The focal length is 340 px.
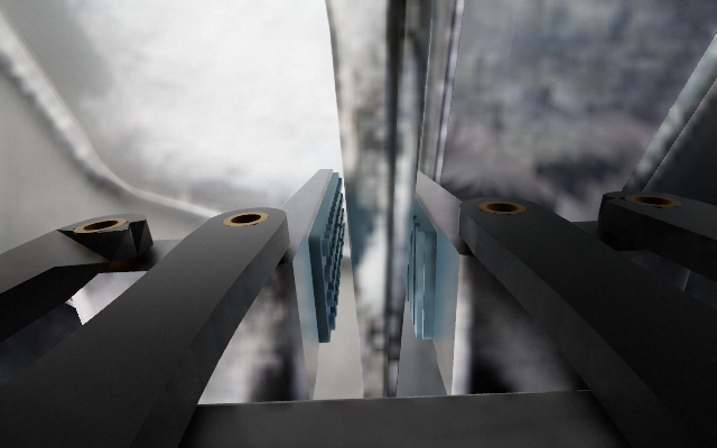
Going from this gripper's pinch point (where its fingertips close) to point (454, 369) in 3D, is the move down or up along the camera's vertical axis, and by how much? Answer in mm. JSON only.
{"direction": "down", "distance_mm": 28}

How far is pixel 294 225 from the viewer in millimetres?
59

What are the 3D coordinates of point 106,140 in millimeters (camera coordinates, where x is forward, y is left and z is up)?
(253, 190, 63)

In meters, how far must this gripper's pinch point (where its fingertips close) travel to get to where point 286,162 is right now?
0.10

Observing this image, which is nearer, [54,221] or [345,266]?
[345,266]

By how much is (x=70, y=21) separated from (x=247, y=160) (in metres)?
0.12

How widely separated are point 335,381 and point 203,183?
0.16 meters

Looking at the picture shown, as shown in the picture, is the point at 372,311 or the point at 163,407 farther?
the point at 372,311

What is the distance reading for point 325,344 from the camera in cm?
19.8

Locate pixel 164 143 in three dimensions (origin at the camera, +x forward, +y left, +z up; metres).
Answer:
(0.228, 0.132, 0.054)

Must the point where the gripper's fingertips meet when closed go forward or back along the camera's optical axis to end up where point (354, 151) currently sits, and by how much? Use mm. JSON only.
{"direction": "back", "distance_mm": 60}

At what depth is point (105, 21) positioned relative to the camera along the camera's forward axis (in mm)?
176

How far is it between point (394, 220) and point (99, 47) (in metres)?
0.22

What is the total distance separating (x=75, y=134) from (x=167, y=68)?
14.2 centimetres

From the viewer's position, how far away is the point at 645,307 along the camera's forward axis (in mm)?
23

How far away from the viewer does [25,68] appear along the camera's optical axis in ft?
0.74

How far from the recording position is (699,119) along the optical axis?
0.20 metres

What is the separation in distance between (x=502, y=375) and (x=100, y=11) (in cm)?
23.7

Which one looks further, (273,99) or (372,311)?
(273,99)

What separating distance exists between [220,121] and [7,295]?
18.2 centimetres

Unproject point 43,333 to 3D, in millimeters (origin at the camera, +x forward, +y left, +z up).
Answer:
(269, 253, -88)

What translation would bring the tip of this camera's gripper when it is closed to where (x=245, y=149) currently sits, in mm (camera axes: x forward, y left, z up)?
(87, 70, 38)

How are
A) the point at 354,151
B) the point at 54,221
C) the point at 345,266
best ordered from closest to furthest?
the point at 354,151 → the point at 345,266 → the point at 54,221

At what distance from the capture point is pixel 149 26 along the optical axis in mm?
167

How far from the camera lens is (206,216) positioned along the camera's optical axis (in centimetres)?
26.7

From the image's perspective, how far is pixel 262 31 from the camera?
14.7 cm

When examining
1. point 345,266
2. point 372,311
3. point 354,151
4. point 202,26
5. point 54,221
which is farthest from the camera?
point 54,221
